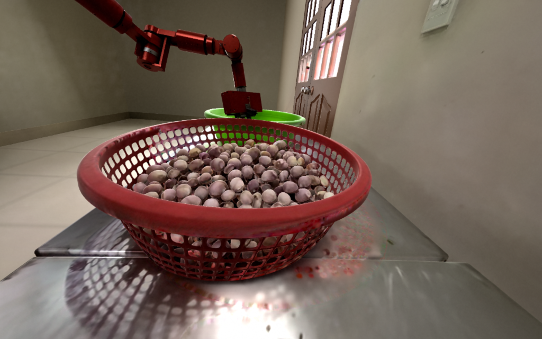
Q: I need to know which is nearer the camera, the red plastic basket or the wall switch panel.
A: the red plastic basket
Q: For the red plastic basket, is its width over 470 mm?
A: nope
